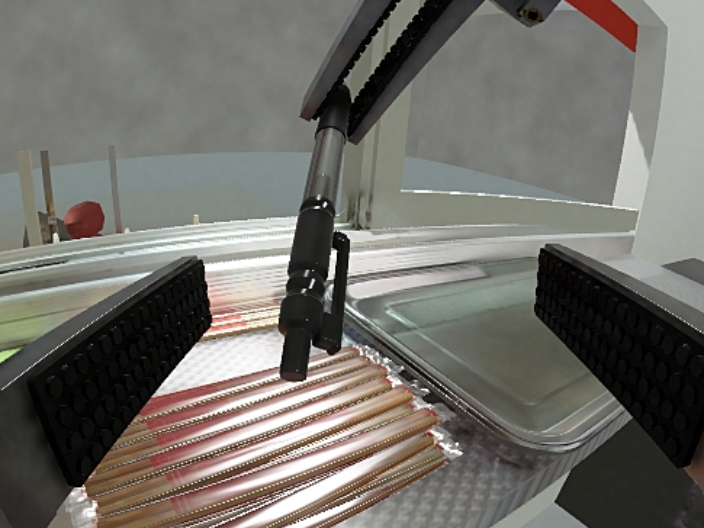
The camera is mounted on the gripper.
what's the in-plane offset to the chopstick packet seen at 275,405 from the tool tip's line
Use a full sentence.
The planar move that aligns the end effector with the chopstick packet seen at 275,405 is 2.1 inches left and 3.8 inches down.
Specify the displacement of the fingertips to point 66,290, resolved along the gripper's left-right, up-down and forward-back axes. Use a full sentence.
The gripper-frame move from the fingertips to point 66,290 is 10.2 inches left, 2.2 inches down and 6.7 inches forward.
fingers to point 23,269 how far
Tell me briefly.
Distance from the fingertips to point 23,269: 13.6 inches.
